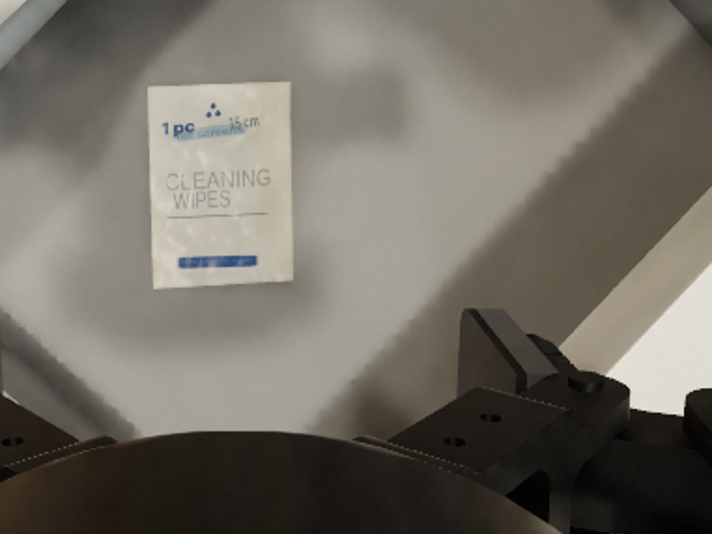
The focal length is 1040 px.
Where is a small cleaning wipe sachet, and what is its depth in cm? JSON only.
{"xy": [208, 200], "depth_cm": 41.6}
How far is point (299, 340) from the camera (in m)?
0.428
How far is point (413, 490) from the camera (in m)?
0.066
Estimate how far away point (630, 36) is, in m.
0.438
